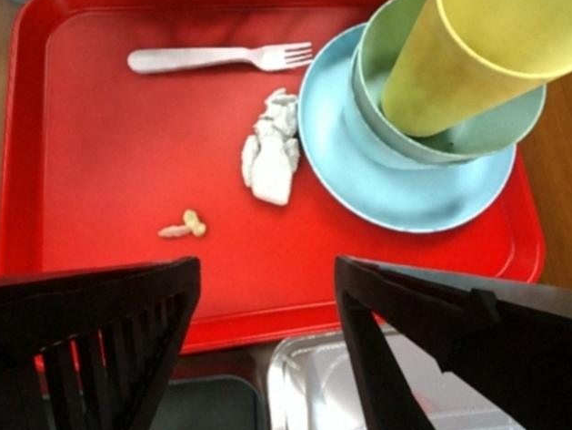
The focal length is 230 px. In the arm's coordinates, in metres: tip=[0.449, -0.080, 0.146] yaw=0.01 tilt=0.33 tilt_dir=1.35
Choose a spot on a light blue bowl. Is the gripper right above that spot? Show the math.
Light blue bowl: at (358, 128)
Where the gripper would land: (267, 249)
Error right in the image ≈ 0.065 m
Error up in the image ≈ 0.088 m
Image right, in the arm's axes = (cos(yaw), sin(yaw)) = (cos(0.01), sin(0.01)) = (1.000, 0.010)
Image up, in the arm's axes = (-sin(yaw), cos(yaw)) = (-0.010, 1.000)
Move = error right × image right + error up × image up = 0.065 × (1.000, 0.010) + 0.088 × (-0.010, 1.000) = (0.064, 0.089) m
New position = tip + move = (0.449, -0.080) + (0.064, 0.089) = (0.513, 0.009) m
Length of the move = √(0.064² + 0.089²) = 0.110 m
Lined up (within 0.02 m)? 0.110 ≥ 0.02, so no
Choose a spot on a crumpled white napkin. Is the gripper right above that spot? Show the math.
Crumpled white napkin: at (276, 167)
Where the gripper would land: (267, 249)
Error right in the image ≈ 0.007 m
Error up in the image ≈ 0.062 m
Image right, in the arm's axes = (cos(yaw), sin(yaw)) = (cos(0.01), sin(0.01)) = (1.000, 0.010)
Image up, in the arm's axes = (-sin(yaw), cos(yaw)) = (-0.010, 1.000)
Move = error right × image right + error up × image up = 0.007 × (1.000, 0.010) + 0.062 × (-0.010, 1.000) = (0.006, 0.062) m
New position = tip + move = (0.449, -0.080) + (0.006, 0.062) = (0.455, -0.018) m
Length of the move = √(0.006² + 0.062²) = 0.062 m
Lined up (within 0.02 m)? 0.062 ≥ 0.02, so no
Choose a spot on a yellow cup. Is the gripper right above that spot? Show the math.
Yellow cup: at (474, 43)
Where the gripper would land: (267, 249)
Error right in the image ≈ 0.136 m
Error up in the image ≈ 0.140 m
Image right, in the arm's axes = (cos(yaw), sin(yaw)) = (cos(0.01), sin(0.01)) = (1.000, 0.010)
Image up, in the arm's axes = (-sin(yaw), cos(yaw)) = (-0.010, 1.000)
Move = error right × image right + error up × image up = 0.136 × (1.000, 0.010) + 0.140 × (-0.010, 1.000) = (0.135, 0.141) m
New position = tip + move = (0.449, -0.080) + (0.135, 0.141) = (0.584, 0.061) m
Length of the move = √(0.135² + 0.141²) = 0.195 m
Lined up (within 0.02 m)? 0.195 ≥ 0.02, so no
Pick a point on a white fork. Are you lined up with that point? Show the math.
White fork: at (147, 59)
Where the gripper would land: (267, 249)
Error right in the image ≈ -0.104 m
Error up in the image ≈ 0.160 m
Image right, in the arm's axes = (cos(yaw), sin(yaw)) = (cos(0.01), sin(0.01)) = (1.000, 0.010)
Image up, in the arm's axes = (-sin(yaw), cos(yaw)) = (-0.010, 1.000)
Move = error right × image right + error up × image up = -0.104 × (1.000, 0.010) + 0.160 × (-0.010, 1.000) = (-0.106, 0.159) m
New position = tip + move = (0.449, -0.080) + (-0.106, 0.159) = (0.343, 0.079) m
Length of the move = √((-0.106)² + 0.159²) = 0.191 m
Lined up (within 0.02 m)? 0.191 ≥ 0.02, so no
